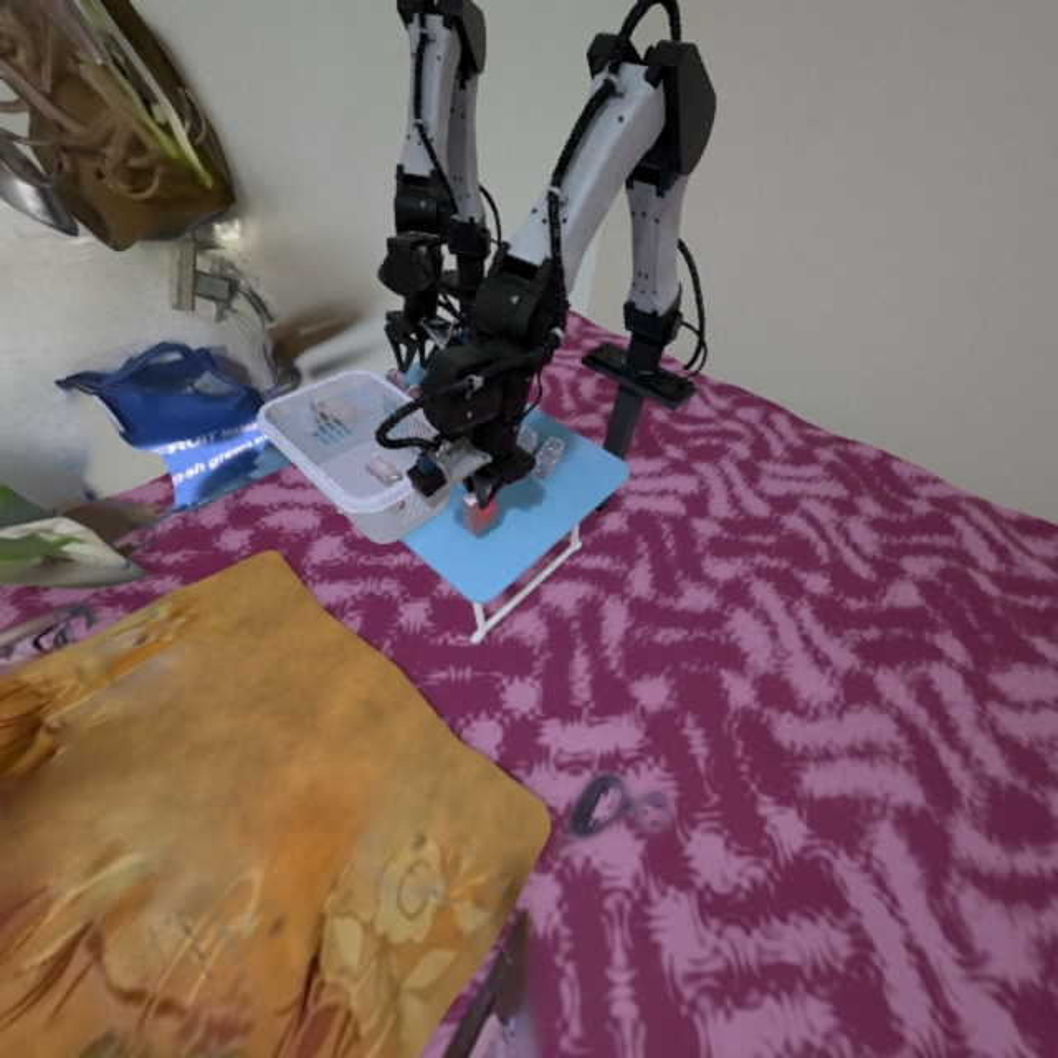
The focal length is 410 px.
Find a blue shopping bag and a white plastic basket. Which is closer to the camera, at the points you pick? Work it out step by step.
Blue shopping bag: pixel (217, 438), depth ~ 92.1 cm
White plastic basket: pixel (354, 387), depth ~ 70.2 cm
Compare the depths: 70.2 < 92.1
Answer: white plastic basket
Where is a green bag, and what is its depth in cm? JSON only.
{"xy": [66, 557], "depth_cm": 66.4}
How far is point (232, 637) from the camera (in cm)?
75.4
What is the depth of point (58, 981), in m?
0.473
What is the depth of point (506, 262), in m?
0.390
